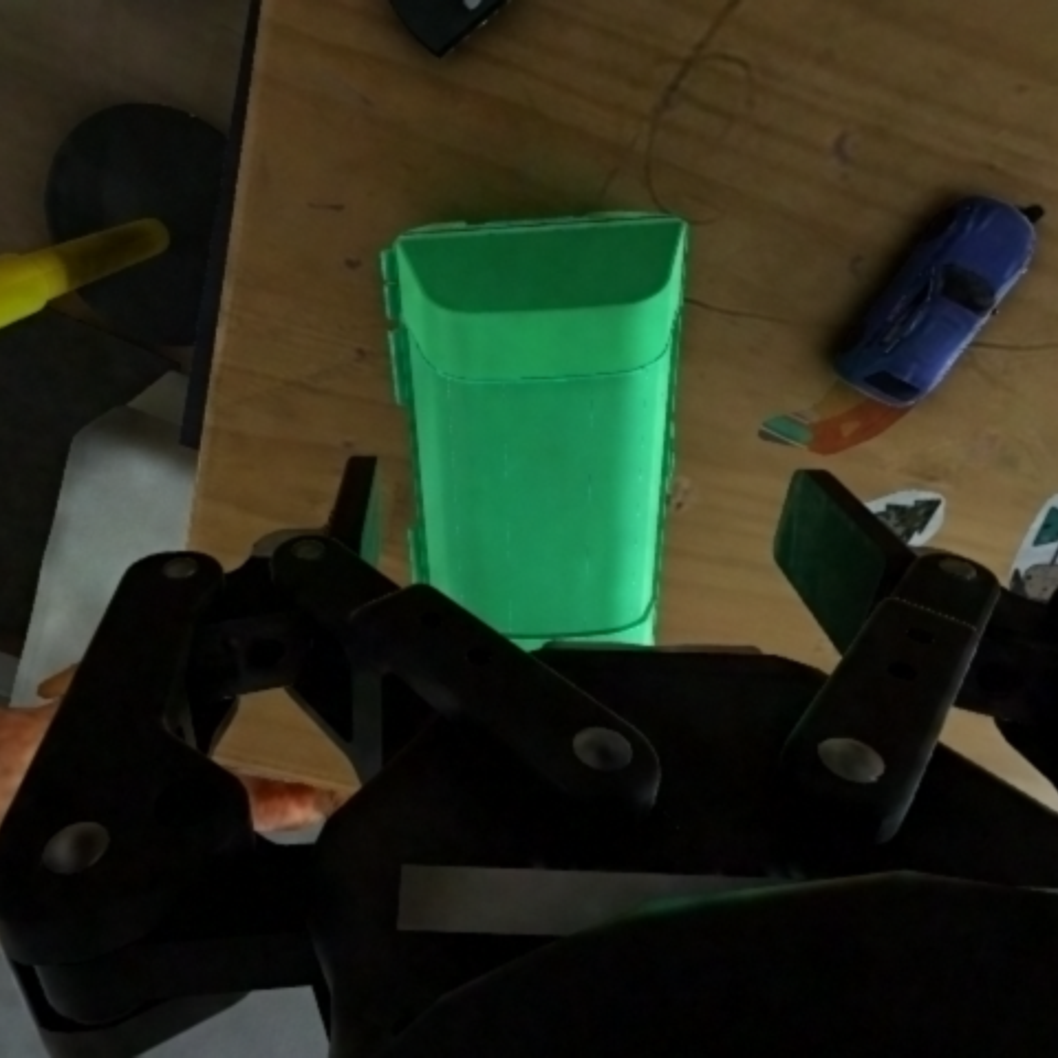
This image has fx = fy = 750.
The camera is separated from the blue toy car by 25 cm.
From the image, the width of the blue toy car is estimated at 3 cm.
